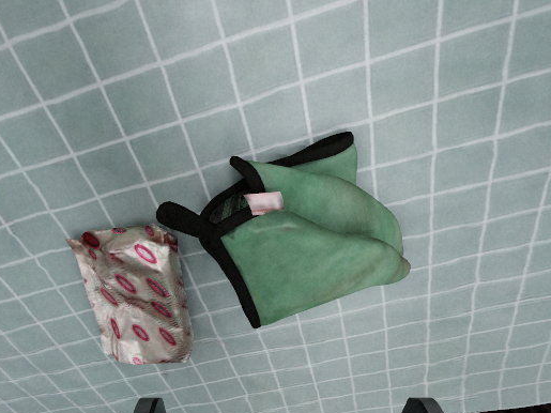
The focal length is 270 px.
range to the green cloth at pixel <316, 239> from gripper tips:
0.093 m
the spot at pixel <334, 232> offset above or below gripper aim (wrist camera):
0.019 m up
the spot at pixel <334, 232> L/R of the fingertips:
right
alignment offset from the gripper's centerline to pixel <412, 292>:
0.162 m right; 0.090 m down
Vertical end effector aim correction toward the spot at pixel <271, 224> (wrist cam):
up
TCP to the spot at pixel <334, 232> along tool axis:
0.096 m
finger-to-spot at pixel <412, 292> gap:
0.248 m
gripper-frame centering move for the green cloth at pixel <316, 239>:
0.029 m right; 0.019 m up
